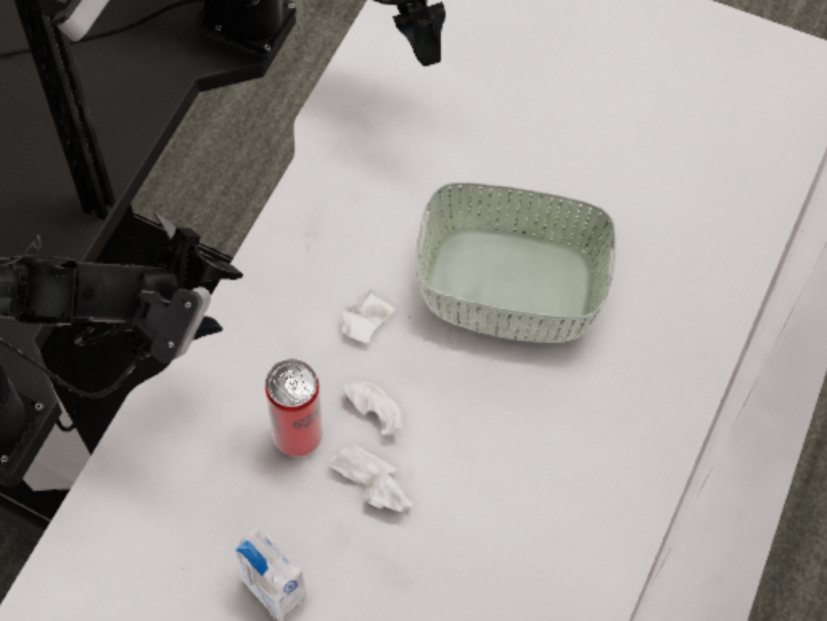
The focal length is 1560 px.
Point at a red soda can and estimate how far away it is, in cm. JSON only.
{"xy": [283, 403], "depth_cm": 161.4}
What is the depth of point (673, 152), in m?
1.890
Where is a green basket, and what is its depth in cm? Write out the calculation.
Location: (538, 304)
Edges: (416, 247), (612, 279)
Size in pixels = sqrt((612 - 416)**2 + (279 - 247)**2) = 199 px
Physical size ~ 21.8 cm
Distance from the camera = focal length * physical size / size in pixels = 1560 * 21.8 / 199 = 170.9 cm
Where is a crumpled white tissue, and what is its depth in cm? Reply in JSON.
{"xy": [361, 396], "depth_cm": 173.7}
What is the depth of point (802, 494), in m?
2.425
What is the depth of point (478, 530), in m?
1.674
